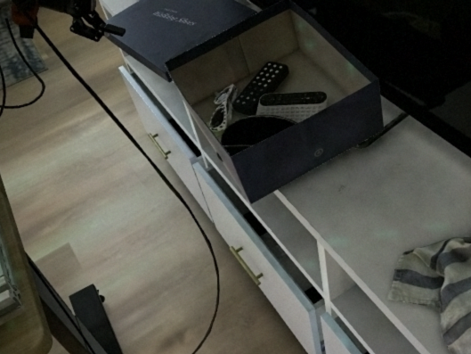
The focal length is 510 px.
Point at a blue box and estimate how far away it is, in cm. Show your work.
Pixel: (361, 106)
Edge pixels: (204, 134), (350, 53)
Size in the image = √((350 − 204)² + (134 − 53)²) = 167 px
Physical size ≈ 28.5 cm
Depth = focal length × physical size / size in the image = 510 × 28.5 / 167 = 87.0 cm
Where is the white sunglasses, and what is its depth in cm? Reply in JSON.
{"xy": [219, 113], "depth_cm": 97.0}
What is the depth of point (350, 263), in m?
0.748
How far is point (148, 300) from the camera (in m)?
1.461
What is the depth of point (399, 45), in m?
0.822
